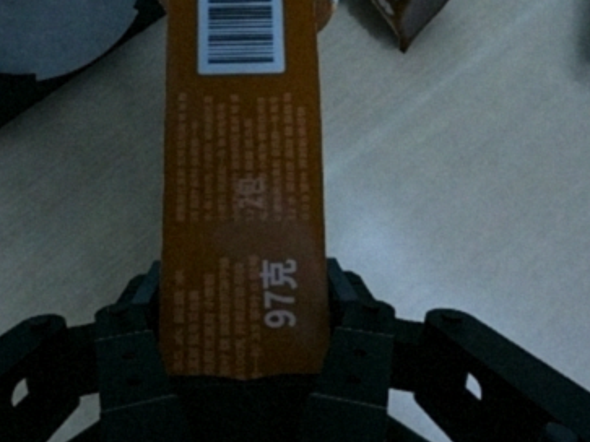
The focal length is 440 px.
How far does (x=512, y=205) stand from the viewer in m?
0.278

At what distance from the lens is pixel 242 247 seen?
0.428ft

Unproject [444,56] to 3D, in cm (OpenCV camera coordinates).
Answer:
(8.9, -9.9, 29.9)

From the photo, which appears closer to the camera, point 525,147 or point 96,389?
point 96,389

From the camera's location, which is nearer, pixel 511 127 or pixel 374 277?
pixel 374 277

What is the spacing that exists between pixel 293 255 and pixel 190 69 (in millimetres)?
70

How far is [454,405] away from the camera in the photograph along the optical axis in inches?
4.29

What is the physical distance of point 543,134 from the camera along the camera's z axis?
29.1 cm

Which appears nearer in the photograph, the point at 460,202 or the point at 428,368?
the point at 428,368

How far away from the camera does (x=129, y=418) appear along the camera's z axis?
2.39 inches

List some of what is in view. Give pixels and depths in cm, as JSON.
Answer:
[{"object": "opened box", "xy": [221, 85], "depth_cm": 14.7}]

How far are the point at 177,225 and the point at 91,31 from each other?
0.592 ft

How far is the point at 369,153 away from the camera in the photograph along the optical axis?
28.0cm

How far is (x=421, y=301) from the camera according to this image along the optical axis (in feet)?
0.853

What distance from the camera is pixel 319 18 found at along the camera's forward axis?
0.212 meters

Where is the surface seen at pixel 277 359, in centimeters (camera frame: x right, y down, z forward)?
(-0.5, 4.0, 12.1)

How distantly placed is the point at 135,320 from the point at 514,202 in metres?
0.243

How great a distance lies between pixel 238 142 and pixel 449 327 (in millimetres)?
81
